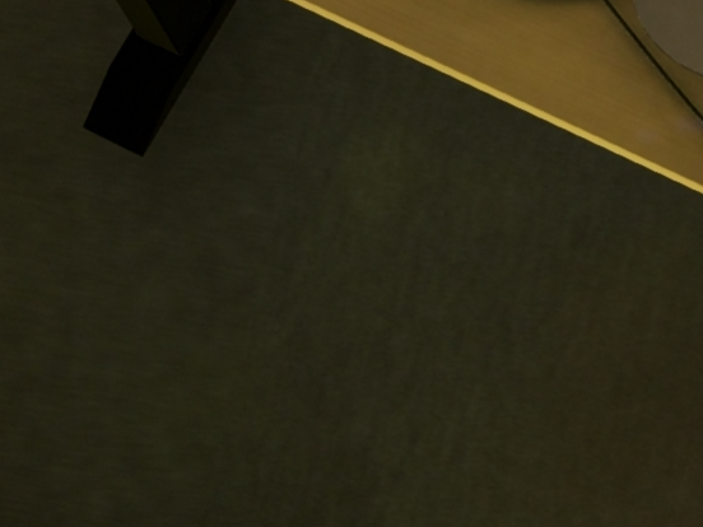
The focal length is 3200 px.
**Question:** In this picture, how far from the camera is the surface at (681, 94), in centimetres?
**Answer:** Around 255 centimetres

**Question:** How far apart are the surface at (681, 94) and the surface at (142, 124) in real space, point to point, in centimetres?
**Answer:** Around 111 centimetres

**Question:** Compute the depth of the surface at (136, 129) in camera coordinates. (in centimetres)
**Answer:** Around 354 centimetres

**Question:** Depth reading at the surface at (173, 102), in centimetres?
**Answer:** Around 355 centimetres

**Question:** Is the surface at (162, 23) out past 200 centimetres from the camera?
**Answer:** Yes

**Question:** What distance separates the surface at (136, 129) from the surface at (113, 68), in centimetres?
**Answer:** Around 7 centimetres

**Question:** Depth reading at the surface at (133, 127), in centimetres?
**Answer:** Around 354 centimetres

